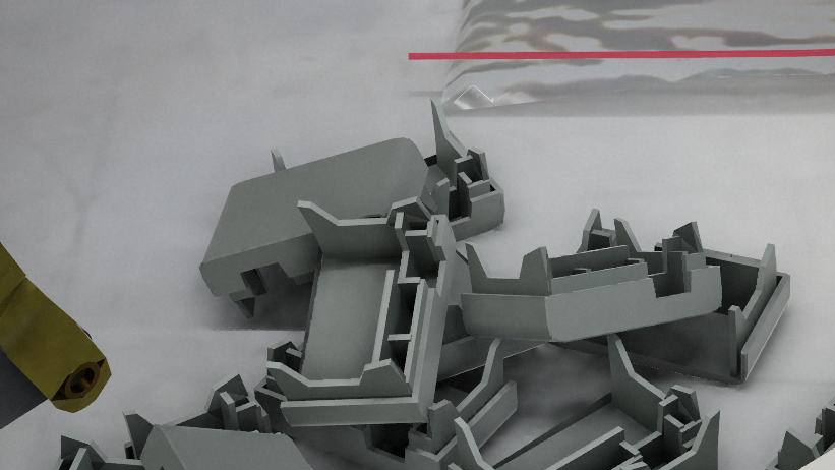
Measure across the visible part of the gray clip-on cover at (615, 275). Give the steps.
Real size ≈ 4.4 cm
Edges: (460, 301), (705, 261)
Size in the image = √((705 − 460)² + (301 − 261)²) = 248 px
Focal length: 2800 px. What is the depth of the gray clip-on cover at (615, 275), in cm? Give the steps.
Distance from the camera = focal length × real size / size in the image = 2800 × 4.4 / 248 = 49.7 cm
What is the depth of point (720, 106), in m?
0.576
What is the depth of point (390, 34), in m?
0.604
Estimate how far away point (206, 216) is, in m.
0.555
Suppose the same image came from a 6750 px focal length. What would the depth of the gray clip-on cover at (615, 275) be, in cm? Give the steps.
Distance from the camera = focal length × real size / size in the image = 6750 × 4.4 / 248 = 119.8 cm
